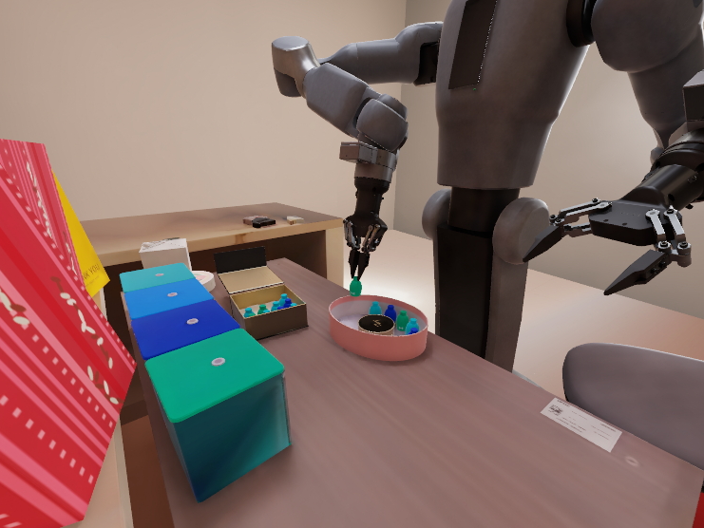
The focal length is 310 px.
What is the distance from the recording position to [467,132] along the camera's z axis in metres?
0.65

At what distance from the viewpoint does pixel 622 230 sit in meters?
0.35

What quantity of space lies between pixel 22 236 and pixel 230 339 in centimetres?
21.8

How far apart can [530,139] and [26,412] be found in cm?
80.9

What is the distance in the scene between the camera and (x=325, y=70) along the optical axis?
687mm

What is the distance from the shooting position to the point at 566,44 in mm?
561

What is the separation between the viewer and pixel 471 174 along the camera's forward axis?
666 millimetres

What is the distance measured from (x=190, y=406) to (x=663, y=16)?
76.5cm

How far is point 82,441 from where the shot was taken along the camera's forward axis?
10.05 inches

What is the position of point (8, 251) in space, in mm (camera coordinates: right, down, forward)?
(-286, -9, 257)

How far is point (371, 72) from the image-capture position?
2.631 ft

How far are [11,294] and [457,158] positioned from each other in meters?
0.71

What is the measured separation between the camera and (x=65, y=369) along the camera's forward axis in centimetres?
26.9

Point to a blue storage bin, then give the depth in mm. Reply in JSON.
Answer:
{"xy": [178, 325], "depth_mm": 427}

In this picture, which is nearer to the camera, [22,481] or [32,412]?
[22,481]

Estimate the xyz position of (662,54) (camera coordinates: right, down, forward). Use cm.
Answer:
(46.1, -30.5, 49.7)

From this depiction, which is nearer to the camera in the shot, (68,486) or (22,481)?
(22,481)

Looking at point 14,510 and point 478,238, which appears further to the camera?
point 478,238

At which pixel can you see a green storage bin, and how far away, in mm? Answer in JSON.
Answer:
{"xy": [199, 381], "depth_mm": 315}
